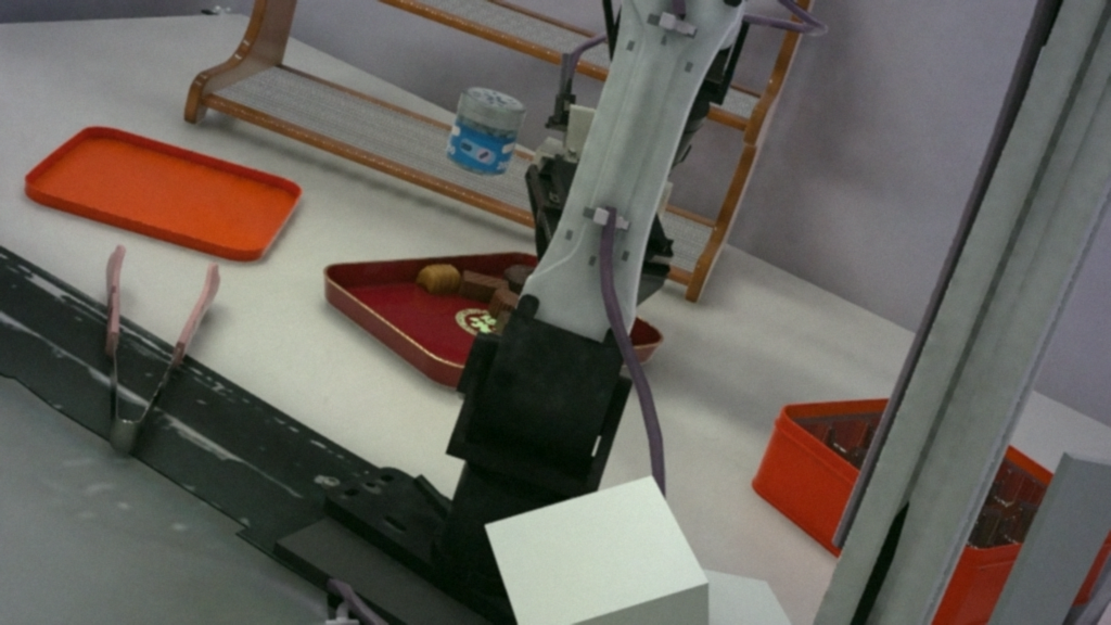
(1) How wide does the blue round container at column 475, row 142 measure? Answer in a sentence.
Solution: I'd say 0.06 m.
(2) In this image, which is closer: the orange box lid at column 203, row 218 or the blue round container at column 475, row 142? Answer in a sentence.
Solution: The orange box lid is nearer.
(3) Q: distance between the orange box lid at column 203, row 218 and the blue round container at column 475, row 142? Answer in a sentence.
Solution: I'd say 0.30 m.
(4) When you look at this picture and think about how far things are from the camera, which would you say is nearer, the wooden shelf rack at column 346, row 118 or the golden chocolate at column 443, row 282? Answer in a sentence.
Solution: The nearer one is the golden chocolate.
